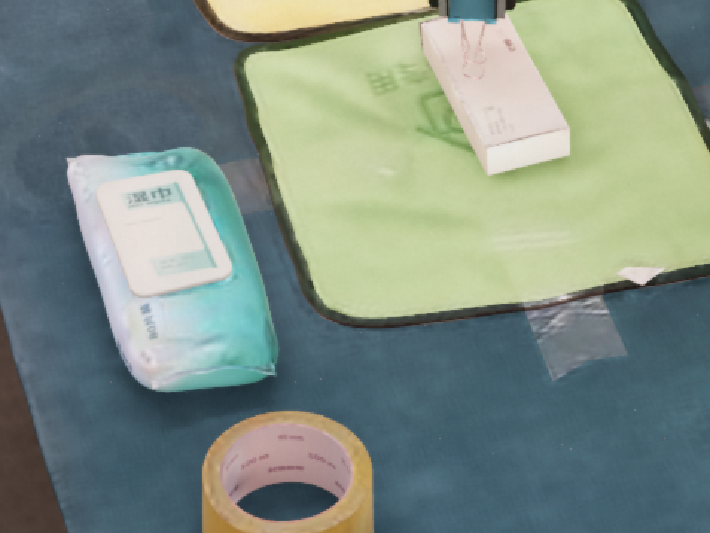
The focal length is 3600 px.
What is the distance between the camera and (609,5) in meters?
2.450

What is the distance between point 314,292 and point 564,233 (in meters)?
0.168

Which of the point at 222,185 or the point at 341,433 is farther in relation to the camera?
the point at 222,185

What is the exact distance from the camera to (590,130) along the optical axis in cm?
236.0

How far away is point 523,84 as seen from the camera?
235.2 centimetres

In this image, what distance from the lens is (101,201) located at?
2.242 metres

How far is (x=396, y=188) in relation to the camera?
2322 millimetres

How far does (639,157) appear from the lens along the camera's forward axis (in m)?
2.341

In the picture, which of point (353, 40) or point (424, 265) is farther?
point (353, 40)

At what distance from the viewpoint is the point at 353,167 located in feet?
7.664

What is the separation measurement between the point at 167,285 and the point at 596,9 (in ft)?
1.385

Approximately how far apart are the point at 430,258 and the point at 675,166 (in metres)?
0.181

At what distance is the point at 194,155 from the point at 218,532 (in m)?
0.307

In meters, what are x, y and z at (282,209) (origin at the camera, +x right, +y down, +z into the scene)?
(-0.047, -0.037, 2.308)

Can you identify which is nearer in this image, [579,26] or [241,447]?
[241,447]

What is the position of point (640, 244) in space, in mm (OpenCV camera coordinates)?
(182, -14, 2283)

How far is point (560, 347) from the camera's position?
2.223m
